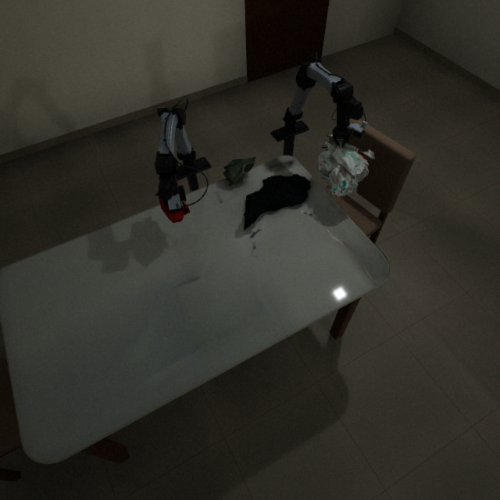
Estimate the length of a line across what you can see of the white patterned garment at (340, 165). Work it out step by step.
Real size ≈ 21.0 cm
Endpoints: (328, 186), (353, 145)
Apparent size = √((353 - 328)² + (186 - 145)²) = 48 px
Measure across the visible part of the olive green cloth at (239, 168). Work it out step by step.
Real size ≈ 12.3 cm
Endpoints: (238, 159), (241, 183)
Apparent size = √((241 - 238)² + (183 - 159)²) = 24 px
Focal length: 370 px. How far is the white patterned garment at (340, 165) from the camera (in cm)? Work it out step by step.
Depth = focal length · real size / apparent size = 370 · 21.0 / 48 = 161.9 cm
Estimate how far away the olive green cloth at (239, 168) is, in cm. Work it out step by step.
Depth = focal length · real size / apparent size = 370 · 12.3 / 24 = 189.6 cm
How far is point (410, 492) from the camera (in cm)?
184.2
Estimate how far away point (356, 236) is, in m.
1.769
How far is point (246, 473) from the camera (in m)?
1.902
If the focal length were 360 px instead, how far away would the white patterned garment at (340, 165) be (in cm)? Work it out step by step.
Depth = focal length · real size / apparent size = 360 · 21.0 / 48 = 157.5 cm
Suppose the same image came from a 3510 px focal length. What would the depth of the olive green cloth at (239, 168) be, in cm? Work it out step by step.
Depth = focal length · real size / apparent size = 3510 · 12.3 / 24 = 1798.9 cm
